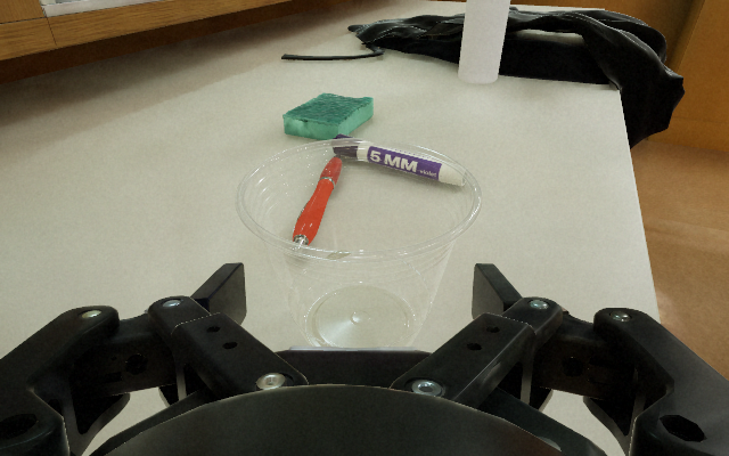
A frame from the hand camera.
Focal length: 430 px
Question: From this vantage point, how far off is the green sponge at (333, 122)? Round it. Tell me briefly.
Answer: 39 centimeters from the camera.

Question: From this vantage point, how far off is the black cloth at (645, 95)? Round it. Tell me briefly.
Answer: 58 centimeters from the camera.

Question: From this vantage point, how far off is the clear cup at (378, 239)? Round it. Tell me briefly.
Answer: 23 centimeters from the camera.

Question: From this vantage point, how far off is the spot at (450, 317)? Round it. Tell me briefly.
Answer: 22 centimeters from the camera.

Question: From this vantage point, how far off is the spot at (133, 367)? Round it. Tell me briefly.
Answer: 11 centimeters from the camera.

